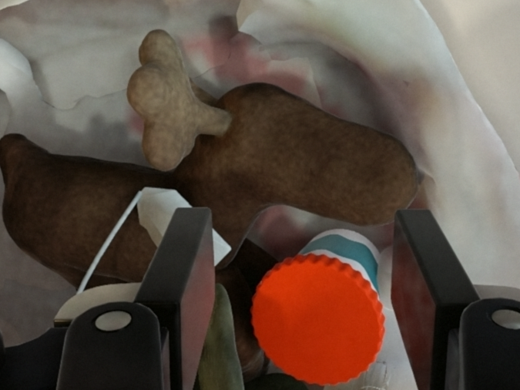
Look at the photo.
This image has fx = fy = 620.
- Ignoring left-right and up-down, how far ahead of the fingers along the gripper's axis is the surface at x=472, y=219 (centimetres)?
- about 8.9 cm
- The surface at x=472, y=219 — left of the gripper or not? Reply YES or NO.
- NO
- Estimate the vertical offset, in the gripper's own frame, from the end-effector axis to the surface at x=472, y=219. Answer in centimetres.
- 3.2 cm down
